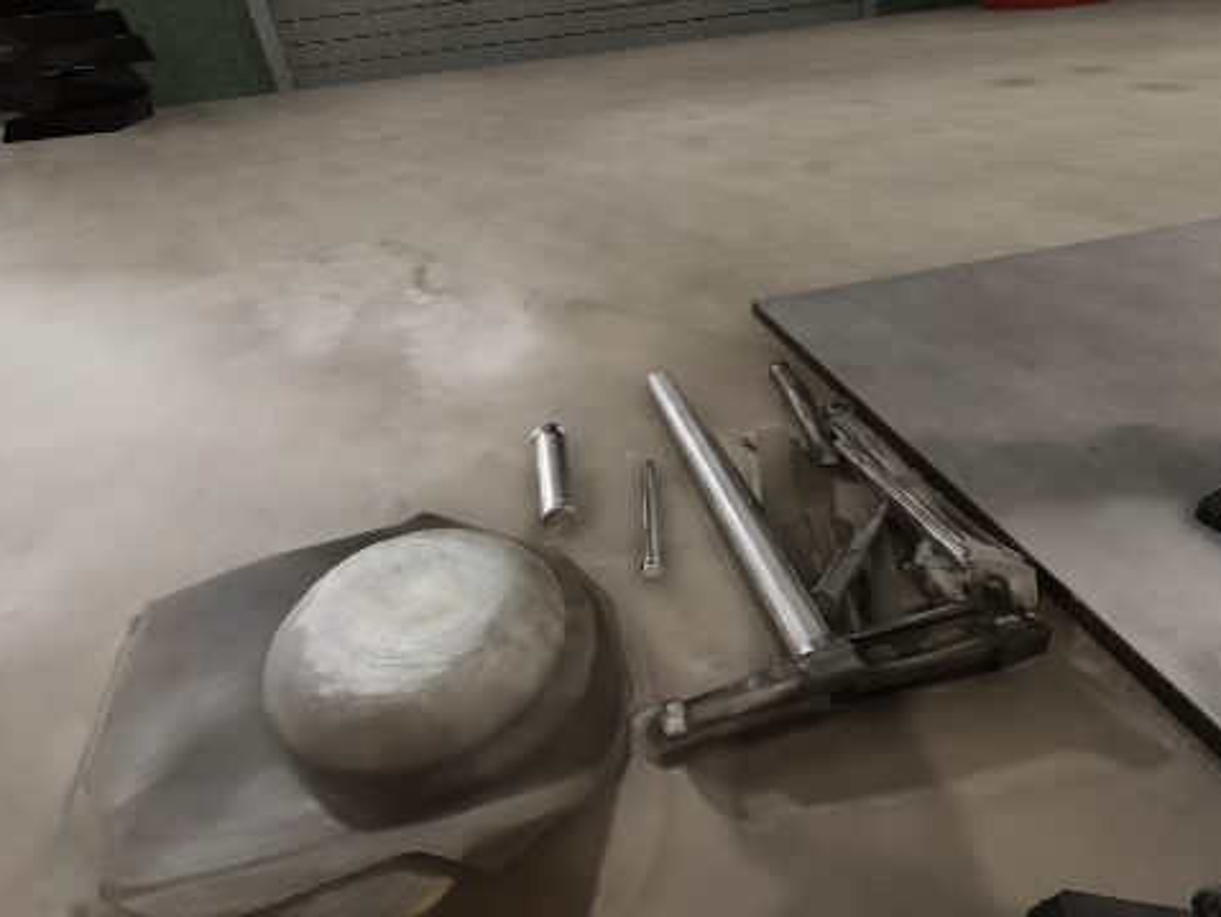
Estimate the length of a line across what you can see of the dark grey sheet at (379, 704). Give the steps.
True size ≈ 27.9 cm
Endpoints: (89, 761), (628, 656)
Size in pixels = √((628 - 89)² + (761 - 656)²) = 549 px
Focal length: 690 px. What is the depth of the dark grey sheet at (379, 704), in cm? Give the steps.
Depth = focal length × true size / size in pixels = 690 × 27.9 / 549 = 35.1 cm
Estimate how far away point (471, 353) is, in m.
0.767
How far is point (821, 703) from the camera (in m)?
0.375
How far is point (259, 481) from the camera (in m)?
0.599
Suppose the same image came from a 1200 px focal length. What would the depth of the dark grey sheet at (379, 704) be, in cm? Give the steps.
Depth = focal length × true size / size in pixels = 1200 × 27.9 / 549 = 61.0 cm
